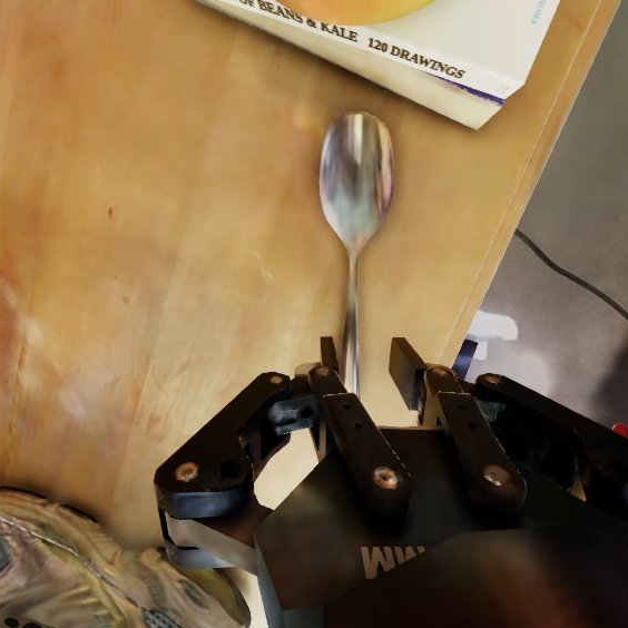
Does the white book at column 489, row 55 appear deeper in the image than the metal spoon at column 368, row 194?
No.

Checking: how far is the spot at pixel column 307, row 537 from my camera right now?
~6.6cm.

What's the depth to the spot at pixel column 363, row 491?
~6.9cm.

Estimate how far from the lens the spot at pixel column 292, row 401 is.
~11.7cm.

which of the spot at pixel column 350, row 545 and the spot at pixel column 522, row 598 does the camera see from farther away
The spot at pixel column 350, row 545.

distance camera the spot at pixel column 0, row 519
~20.2cm.

